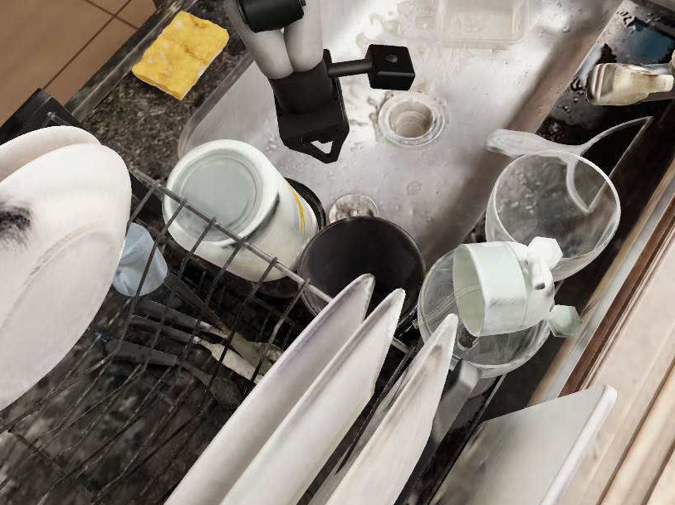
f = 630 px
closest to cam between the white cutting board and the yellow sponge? The white cutting board
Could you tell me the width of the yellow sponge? 7.2cm
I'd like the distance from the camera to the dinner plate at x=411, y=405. 22.2cm
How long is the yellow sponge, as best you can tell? 10.7cm
